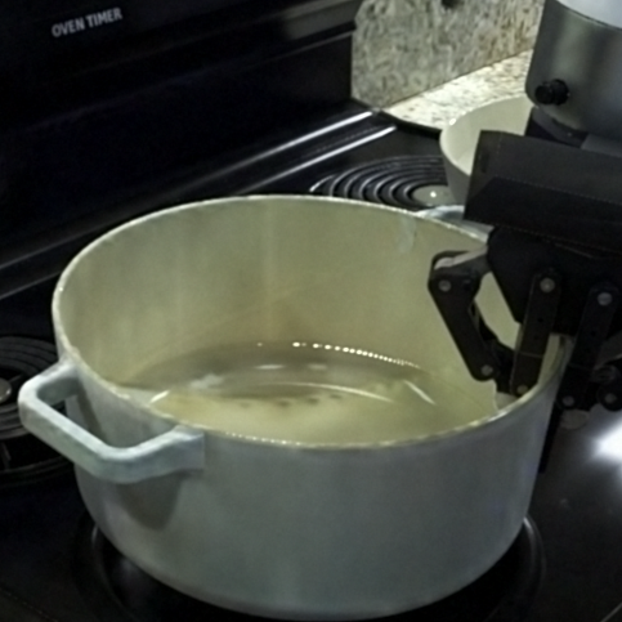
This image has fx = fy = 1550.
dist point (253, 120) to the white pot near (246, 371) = 0.543m
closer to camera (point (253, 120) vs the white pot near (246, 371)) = the white pot near (246, 371)
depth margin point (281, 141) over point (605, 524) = 0.514m
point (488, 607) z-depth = 0.787m
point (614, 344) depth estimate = 1.027m
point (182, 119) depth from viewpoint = 1.284m
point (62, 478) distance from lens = 0.862m
